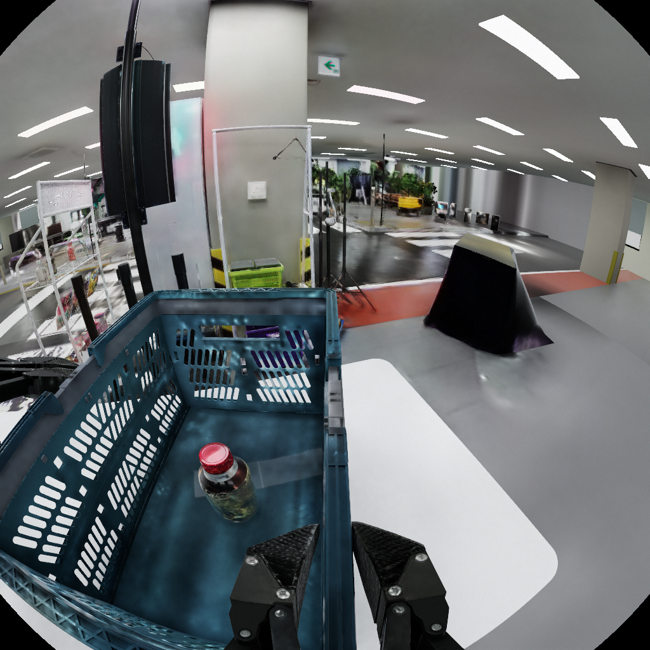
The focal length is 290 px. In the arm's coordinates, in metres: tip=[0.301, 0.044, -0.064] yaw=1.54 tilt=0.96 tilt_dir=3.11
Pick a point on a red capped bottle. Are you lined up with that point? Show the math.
Red capped bottle: pixel (222, 489)
Where the gripper would land if lowered straight down: (332, 538)
Error right in the image ≈ -0.122 m
Error up in the image ≈ 0.089 m
Image right, in the arm's axes = (cos(yaw), sin(yaw)) = (cos(1.54), sin(1.54)) = (0.031, 1.000)
Image up, in the arm's axes = (-sin(yaw), cos(yaw)) = (-1.000, 0.031)
Move = error right · image right + error up · image up = -0.122 · (0.031, 1.000) + 0.089 · (-1.000, 0.031) = (-0.093, -0.119) m
Target = tip + move = (0.301, 0.044) + (-0.093, -0.119) = (0.208, -0.075) m
Distance to move = √((-0.093)² + (-0.119)²) = 0.151 m
Lined up (within 0.02 m)? 0.151 ≥ 0.02, so no
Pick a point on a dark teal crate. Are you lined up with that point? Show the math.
Dark teal crate: pixel (190, 563)
Where the gripper would land if lowered straight down: (332, 538)
Error right in the image ≈ -0.177 m
Error up in the image ≈ 0.010 m (measured in the arm's xy plane; from this camera angle, the point appears below the landing spot)
Image right, in the arm's axes = (cos(yaw), sin(yaw)) = (cos(1.54), sin(1.54)) = (0.031, 1.000)
Image up, in the arm's axes = (-sin(yaw), cos(yaw)) = (-1.000, 0.031)
Move = error right · image right + error up · image up = -0.177 · (0.031, 1.000) + 0.010 · (-1.000, 0.031) = (-0.015, -0.177) m
Target = tip + move = (0.301, 0.044) + (-0.015, -0.177) = (0.286, -0.133) m
Distance to move = √((-0.015)² + (-0.177)²) = 0.178 m
Lined up (within 0.02 m)? 0.178 ≥ 0.02, so no
